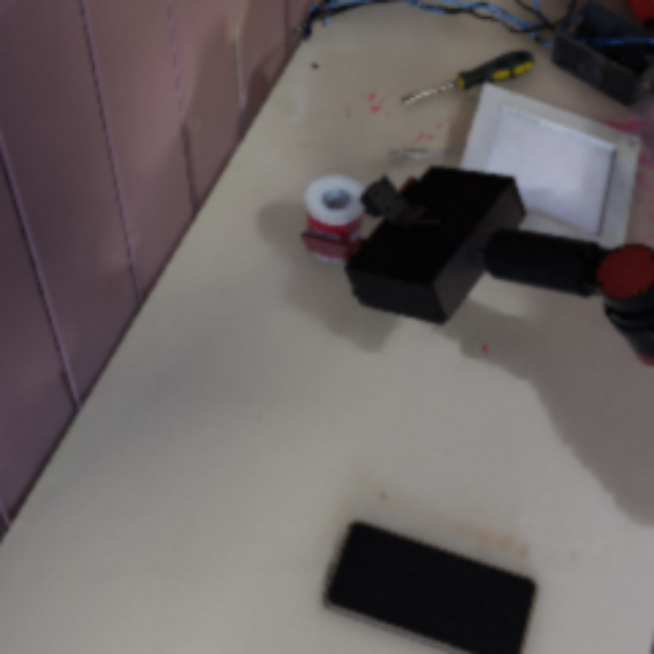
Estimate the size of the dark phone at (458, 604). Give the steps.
Physical size: about 15.1 cm
Edges: (334, 563), (529, 628)
Size in pixels = sqrt((529 - 334)^2 + (628 - 563)^2) = 206 px
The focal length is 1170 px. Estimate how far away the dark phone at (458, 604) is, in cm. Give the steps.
Distance from the camera = focal length * physical size / size in pixels = 1170 * 15.1 / 206 = 85.8 cm
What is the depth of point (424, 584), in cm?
87.9
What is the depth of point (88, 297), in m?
0.931
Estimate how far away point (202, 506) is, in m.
0.927
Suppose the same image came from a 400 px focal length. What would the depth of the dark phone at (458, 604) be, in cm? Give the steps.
Distance from the camera = focal length * physical size / size in pixels = 400 * 15.1 / 206 = 29.3 cm
